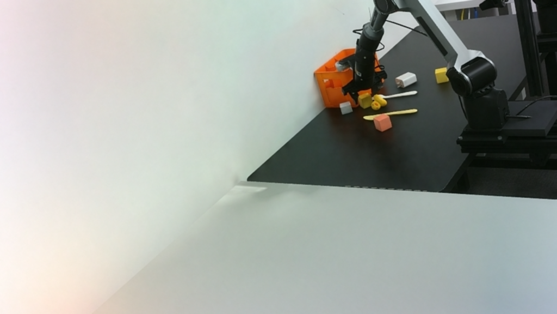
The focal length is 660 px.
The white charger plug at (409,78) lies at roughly 2.11m from the camera.
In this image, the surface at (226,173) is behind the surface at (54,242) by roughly 0.41m.
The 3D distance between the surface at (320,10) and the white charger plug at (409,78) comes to 0.36m.
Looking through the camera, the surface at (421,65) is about 2.24m away.
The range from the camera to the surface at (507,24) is 2.34m.
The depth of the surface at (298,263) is 1.40m.
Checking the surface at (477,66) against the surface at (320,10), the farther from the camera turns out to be the surface at (320,10).
